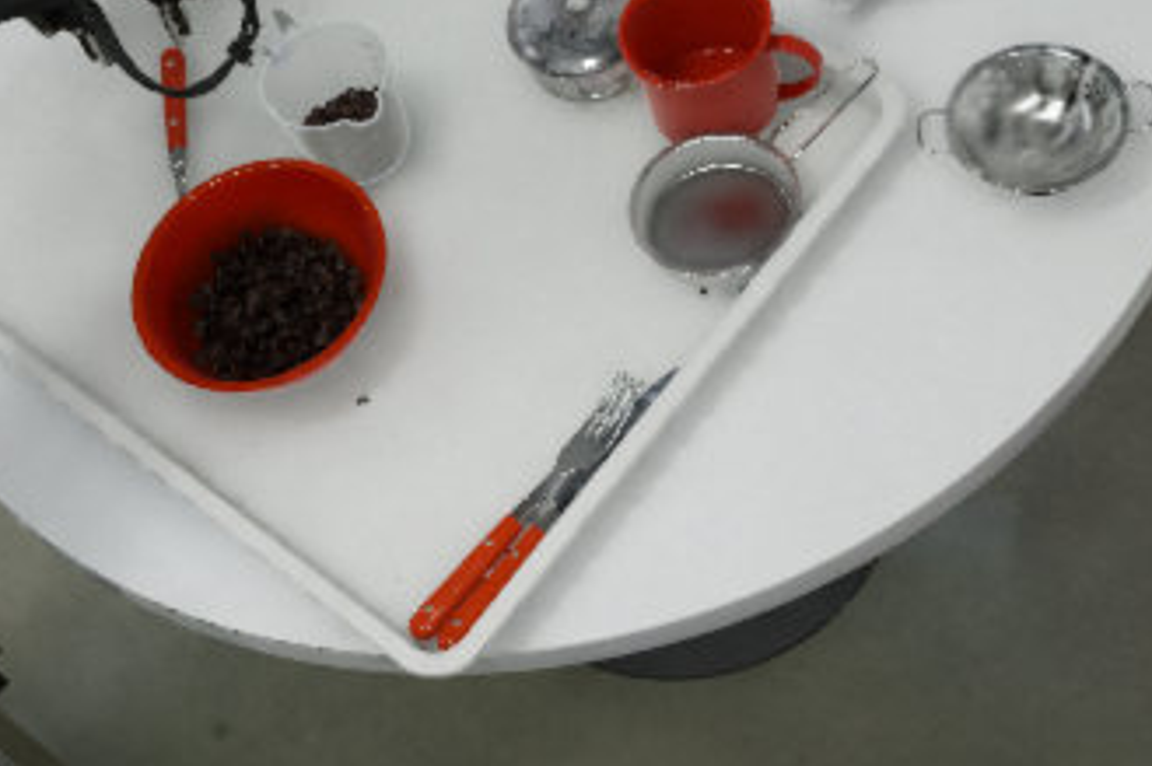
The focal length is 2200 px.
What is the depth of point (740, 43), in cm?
136.3
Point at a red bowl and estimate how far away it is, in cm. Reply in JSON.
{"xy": [162, 330], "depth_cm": 134.8}
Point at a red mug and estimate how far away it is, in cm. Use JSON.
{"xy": [677, 19], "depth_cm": 134.9}
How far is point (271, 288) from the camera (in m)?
1.364
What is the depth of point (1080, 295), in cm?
121.6
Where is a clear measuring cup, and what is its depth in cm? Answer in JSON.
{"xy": [348, 68], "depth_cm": 141.5}
